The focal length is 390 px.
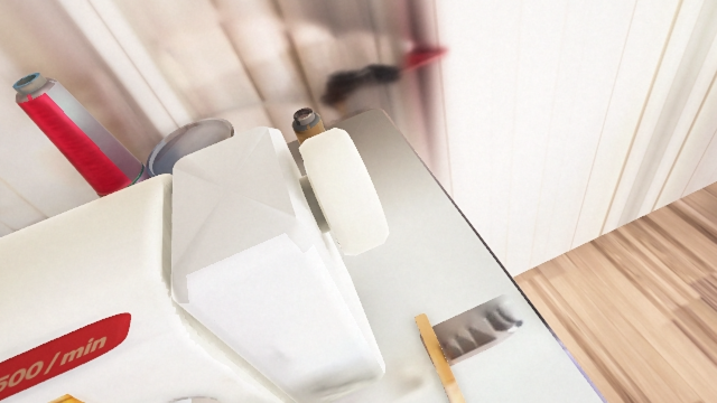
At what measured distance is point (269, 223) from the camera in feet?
0.673

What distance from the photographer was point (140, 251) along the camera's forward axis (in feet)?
0.662

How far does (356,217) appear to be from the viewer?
0.724 feet

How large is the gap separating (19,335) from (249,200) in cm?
12.8

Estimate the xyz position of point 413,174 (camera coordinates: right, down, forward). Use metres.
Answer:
(0.070, -0.035, 0.496)

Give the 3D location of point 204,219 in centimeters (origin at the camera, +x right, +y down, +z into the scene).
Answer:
(-8.6, 1.0, 21.9)

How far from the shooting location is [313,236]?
0.203m

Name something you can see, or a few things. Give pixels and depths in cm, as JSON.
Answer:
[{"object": "wooden stick", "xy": [429, 339], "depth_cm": 34.9}, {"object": "white sewing machine handwheel", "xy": [345, 194], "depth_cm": 21.7}, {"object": "red thread cone", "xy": [104, 161], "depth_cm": 44.4}]

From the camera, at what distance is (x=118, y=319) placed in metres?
0.198

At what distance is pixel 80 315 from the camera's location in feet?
0.646

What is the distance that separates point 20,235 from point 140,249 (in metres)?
0.098

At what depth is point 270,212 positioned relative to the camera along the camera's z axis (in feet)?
0.691

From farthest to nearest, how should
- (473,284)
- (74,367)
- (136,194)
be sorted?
(473,284), (136,194), (74,367)

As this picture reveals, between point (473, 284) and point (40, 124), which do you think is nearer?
point (473, 284)

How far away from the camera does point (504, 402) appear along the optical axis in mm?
305

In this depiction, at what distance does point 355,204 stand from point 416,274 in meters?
0.204

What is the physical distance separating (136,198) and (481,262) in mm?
306

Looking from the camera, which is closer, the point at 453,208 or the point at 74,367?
the point at 74,367
